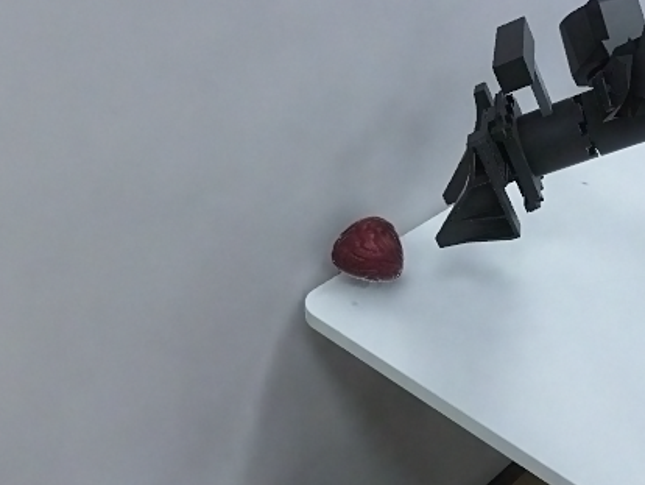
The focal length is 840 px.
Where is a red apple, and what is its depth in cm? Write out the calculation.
Position in the image: (376, 259)
Endpoints: (331, 249), (403, 249)
Apparent size = 403 - 331 = 72 px
Actual size ≈ 7.0 cm
Distance from the camera = focal length × actual size / apparent size = 840 × 7.0 / 72 = 81.7 cm
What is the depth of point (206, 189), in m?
0.715
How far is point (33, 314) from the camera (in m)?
0.648
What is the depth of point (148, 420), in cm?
79.4
